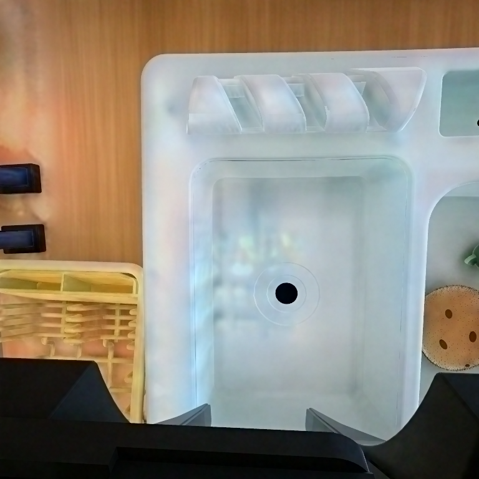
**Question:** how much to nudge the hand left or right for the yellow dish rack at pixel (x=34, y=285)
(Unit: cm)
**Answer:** Just about 19.6cm to the left.

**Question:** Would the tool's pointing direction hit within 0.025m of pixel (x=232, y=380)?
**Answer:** No

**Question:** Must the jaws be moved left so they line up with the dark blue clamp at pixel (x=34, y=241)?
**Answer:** Yes

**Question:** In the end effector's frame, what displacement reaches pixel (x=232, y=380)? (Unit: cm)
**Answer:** Move 1.9cm to the left, 5.7cm down and 7.5cm forward.

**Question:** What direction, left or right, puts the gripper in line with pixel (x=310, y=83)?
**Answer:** Pixel (x=310, y=83)? right.

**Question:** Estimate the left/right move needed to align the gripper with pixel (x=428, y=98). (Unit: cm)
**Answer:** Best guess: 8.7cm to the right.

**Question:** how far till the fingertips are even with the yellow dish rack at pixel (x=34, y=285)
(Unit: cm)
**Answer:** 11.6cm.

